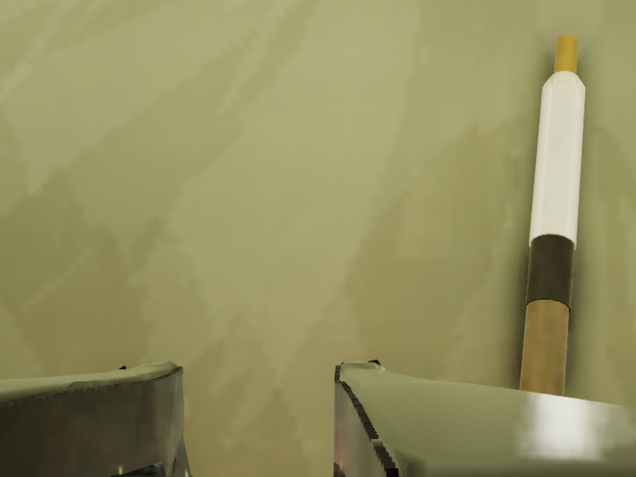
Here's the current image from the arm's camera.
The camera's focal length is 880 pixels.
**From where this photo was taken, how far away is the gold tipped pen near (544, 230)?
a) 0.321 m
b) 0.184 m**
b) 0.184 m

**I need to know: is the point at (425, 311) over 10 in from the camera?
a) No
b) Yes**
a) No

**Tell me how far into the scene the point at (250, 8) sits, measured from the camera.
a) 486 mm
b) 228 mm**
b) 228 mm

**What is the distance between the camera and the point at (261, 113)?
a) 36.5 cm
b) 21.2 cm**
b) 21.2 cm

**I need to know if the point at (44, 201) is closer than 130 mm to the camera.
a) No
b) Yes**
a) No

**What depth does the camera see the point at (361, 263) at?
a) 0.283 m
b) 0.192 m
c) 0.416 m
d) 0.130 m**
b) 0.192 m

